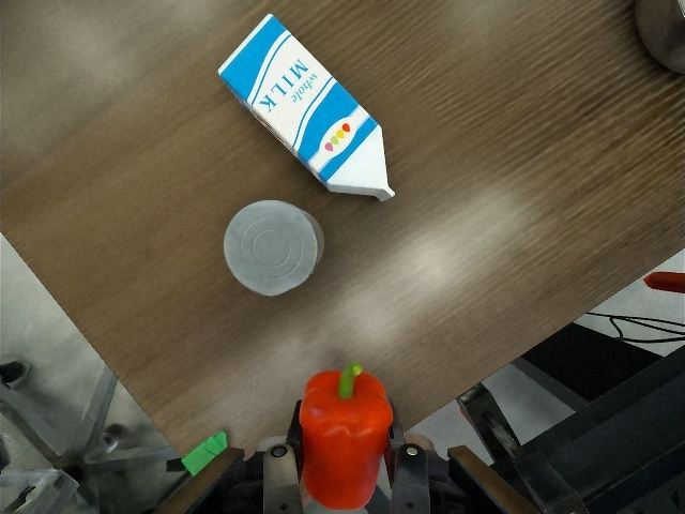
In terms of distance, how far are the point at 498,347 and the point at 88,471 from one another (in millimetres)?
1018

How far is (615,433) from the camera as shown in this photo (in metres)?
0.20

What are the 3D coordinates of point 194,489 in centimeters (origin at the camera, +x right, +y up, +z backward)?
(-4.9, -7.8, -10.4)

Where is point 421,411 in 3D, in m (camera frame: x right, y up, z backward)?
(0.054, -0.106, -0.214)

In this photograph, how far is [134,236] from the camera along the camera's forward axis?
199mm

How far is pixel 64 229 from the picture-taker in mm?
198

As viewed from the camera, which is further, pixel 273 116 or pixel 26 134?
pixel 26 134

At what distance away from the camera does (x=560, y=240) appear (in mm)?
205

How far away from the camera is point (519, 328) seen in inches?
8.26

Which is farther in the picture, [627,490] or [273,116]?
[627,490]

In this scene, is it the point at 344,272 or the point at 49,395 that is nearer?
the point at 344,272

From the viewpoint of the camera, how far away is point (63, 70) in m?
0.19

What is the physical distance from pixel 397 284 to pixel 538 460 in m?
0.12

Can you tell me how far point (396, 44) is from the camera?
192 millimetres

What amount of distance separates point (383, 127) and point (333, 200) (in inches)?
2.18

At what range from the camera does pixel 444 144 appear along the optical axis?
19.8cm

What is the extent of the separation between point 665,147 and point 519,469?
0.719 ft

